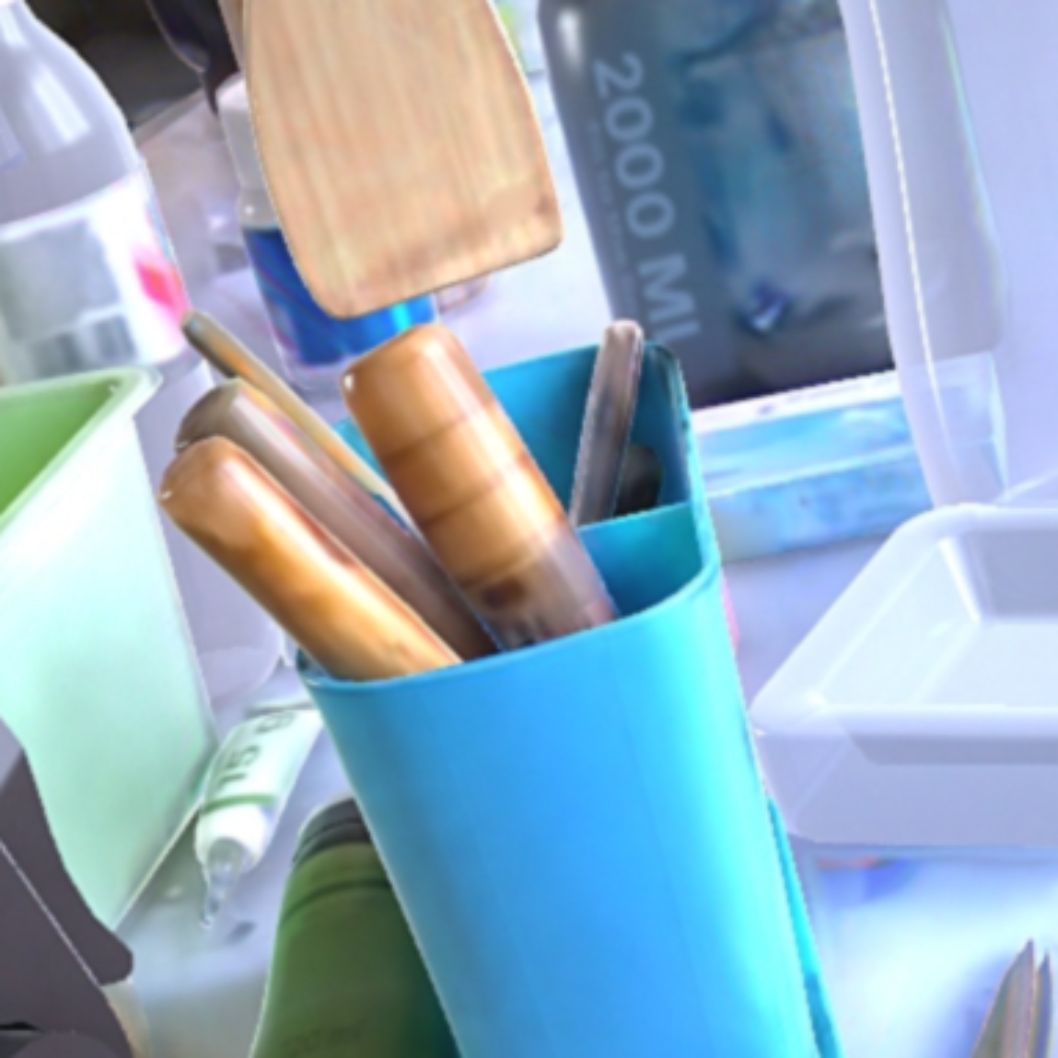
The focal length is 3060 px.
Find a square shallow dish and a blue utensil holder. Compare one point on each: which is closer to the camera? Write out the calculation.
Square shallow dish: pixel (979, 727), depth ≈ 68.8 cm
Blue utensil holder: pixel (658, 888), depth ≈ 56.3 cm
Comparison: 56.3 < 68.8
Closer to the camera: blue utensil holder
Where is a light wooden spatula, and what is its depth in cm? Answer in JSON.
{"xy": [424, 67], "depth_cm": 58.7}
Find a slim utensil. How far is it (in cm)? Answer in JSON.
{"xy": [617, 346], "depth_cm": 66.4}
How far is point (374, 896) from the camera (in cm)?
68.7
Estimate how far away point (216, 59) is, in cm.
153.7
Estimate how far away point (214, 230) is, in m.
1.401
